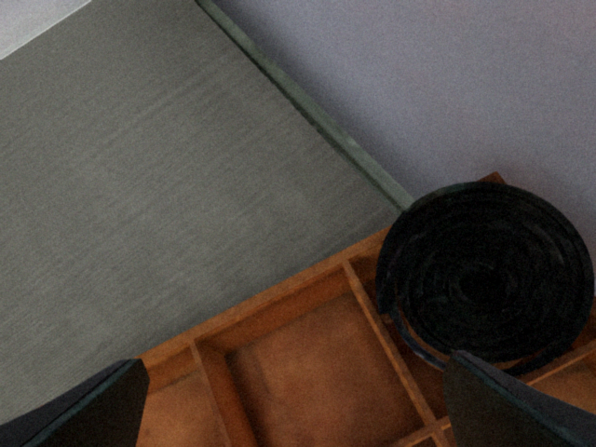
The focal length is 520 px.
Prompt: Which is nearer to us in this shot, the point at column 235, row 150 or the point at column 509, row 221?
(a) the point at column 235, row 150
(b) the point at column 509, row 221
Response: b

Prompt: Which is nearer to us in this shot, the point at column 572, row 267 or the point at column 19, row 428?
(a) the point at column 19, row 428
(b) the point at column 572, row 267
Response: a

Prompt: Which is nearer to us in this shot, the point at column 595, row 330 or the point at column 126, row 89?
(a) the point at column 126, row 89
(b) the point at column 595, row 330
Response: b

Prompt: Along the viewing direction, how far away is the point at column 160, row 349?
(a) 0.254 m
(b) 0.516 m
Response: a

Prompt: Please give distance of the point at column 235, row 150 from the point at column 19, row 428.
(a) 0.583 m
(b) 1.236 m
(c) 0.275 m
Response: c

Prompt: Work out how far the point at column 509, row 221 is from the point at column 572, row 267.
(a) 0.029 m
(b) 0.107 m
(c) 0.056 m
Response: a

